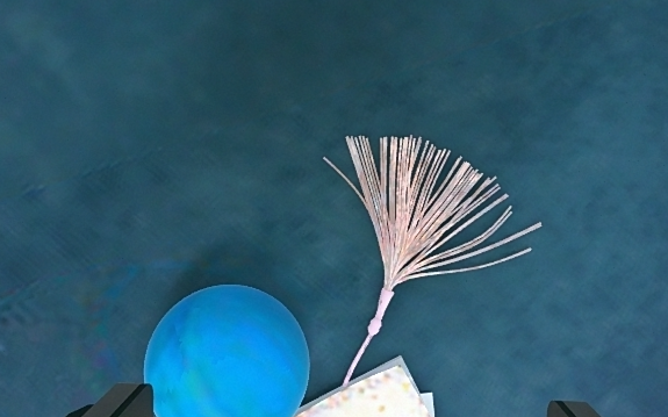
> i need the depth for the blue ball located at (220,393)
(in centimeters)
21.7 cm.
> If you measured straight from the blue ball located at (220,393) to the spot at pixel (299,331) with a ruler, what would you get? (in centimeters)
4.1 cm.
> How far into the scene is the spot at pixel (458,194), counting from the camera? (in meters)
0.271 m.
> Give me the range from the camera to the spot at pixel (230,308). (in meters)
0.230 m.
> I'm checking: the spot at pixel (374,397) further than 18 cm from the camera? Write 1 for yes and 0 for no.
1
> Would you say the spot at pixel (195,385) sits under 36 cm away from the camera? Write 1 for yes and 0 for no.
1
